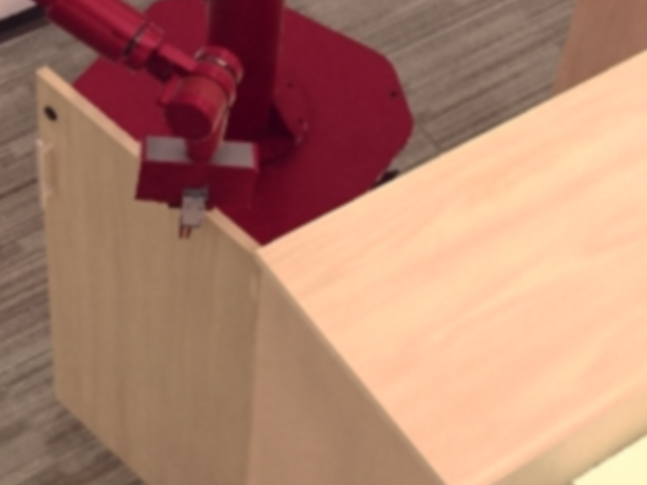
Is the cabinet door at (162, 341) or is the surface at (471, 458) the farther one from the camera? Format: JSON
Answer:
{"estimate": "cabinet door at (162, 341)"}
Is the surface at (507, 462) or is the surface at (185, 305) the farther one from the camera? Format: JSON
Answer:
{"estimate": "surface at (185, 305)"}
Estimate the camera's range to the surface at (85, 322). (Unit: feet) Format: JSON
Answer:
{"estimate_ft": 8.9}
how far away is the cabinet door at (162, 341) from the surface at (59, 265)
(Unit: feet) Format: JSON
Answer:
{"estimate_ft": 0.8}
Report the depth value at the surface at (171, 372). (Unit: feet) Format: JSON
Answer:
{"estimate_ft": 8.4}
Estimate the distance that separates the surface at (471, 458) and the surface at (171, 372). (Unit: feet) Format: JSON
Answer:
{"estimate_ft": 2.2}
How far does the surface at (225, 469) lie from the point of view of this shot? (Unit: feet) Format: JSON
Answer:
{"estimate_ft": 8.6}
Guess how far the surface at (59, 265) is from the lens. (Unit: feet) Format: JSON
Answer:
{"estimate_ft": 8.7}
